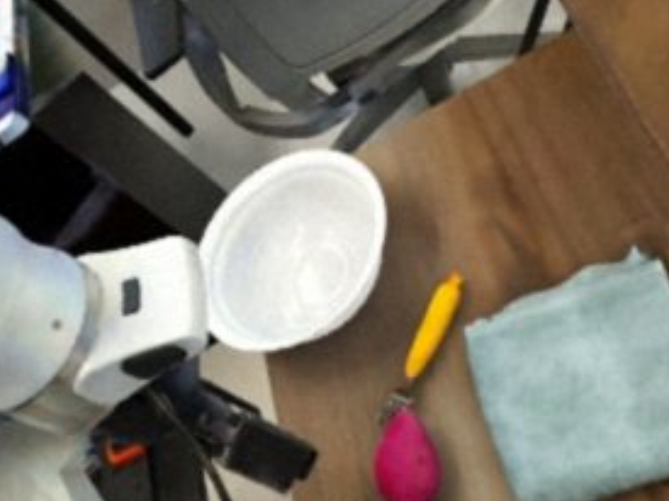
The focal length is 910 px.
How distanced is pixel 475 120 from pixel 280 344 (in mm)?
299

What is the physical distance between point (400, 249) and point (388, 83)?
0.586 meters

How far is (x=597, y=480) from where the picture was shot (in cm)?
65.9

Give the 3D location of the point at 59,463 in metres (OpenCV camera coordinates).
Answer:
(-0.145, 0.112, 0.485)

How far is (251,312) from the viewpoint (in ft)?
2.938

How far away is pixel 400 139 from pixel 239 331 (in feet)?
0.863

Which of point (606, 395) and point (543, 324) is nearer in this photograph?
point (606, 395)

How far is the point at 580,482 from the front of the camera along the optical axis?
0.663m

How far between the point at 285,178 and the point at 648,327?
0.378 metres

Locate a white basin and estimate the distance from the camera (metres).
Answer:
(305, 280), 0.903 metres

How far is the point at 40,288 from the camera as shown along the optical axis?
436 mm

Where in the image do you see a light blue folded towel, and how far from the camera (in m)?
[631, 419], 0.666 m

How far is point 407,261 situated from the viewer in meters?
0.858

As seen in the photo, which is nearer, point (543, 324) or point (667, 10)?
point (667, 10)

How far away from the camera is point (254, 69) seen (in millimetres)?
1379

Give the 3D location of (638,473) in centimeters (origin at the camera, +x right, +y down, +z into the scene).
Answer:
(21.4, 15.6, 65.0)

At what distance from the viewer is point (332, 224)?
914 mm

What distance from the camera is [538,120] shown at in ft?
2.811
